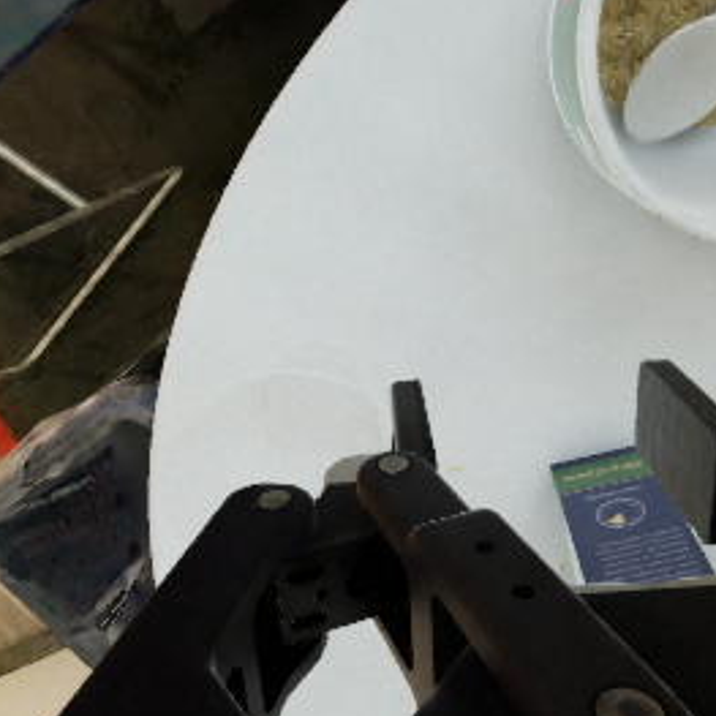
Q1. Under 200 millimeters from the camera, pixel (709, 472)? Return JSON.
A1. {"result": true}

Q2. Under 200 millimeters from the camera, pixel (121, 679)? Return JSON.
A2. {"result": true}

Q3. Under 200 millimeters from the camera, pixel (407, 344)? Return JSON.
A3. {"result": false}

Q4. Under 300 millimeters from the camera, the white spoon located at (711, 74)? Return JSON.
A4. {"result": true}

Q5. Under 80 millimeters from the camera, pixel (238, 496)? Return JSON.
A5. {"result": false}

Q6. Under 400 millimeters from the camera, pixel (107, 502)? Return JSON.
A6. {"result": false}

